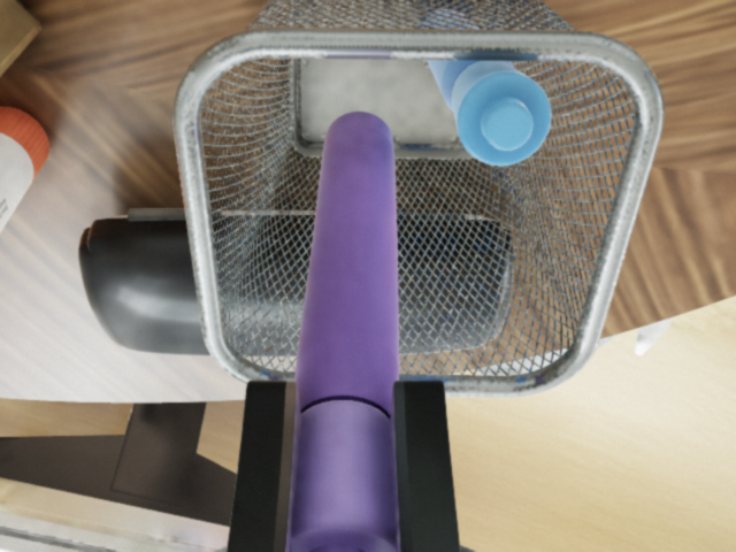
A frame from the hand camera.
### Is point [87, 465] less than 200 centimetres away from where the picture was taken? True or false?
true

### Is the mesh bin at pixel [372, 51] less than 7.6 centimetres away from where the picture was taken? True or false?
false

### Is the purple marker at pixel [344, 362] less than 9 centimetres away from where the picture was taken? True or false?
false

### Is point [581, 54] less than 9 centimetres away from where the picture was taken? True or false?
false

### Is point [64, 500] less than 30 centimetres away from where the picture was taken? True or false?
false

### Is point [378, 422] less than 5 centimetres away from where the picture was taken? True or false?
false

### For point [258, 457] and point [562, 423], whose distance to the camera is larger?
point [562, 423]

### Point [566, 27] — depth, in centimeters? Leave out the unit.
17.6

